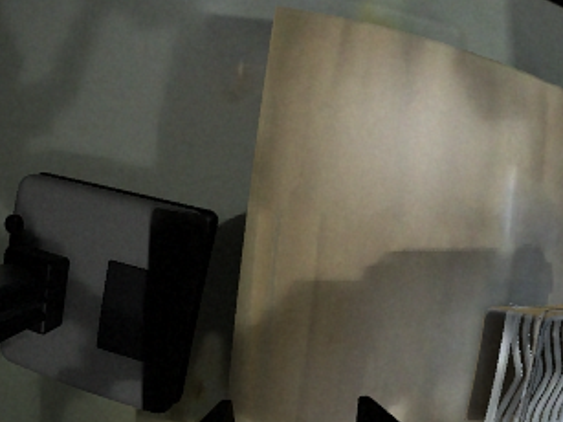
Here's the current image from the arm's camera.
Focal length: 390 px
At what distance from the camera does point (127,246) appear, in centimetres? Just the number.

76.0

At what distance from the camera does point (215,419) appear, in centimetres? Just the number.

8.5

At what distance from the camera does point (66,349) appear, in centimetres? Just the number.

74.9

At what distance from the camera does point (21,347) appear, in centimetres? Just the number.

74.3

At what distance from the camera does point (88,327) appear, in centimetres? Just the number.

75.3

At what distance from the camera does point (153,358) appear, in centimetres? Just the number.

75.1

